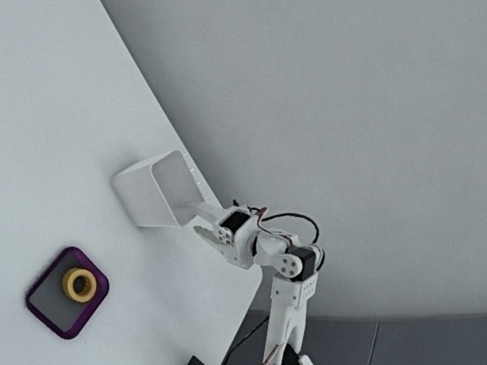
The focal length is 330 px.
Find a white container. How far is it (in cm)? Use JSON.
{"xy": [163, 203], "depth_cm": 40.7}
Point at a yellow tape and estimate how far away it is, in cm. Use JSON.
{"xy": [69, 277], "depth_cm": 35.5}
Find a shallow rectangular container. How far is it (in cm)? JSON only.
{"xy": [43, 293], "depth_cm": 33.7}
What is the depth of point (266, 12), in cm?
45.0
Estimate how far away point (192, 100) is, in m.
0.60
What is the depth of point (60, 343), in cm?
33.9
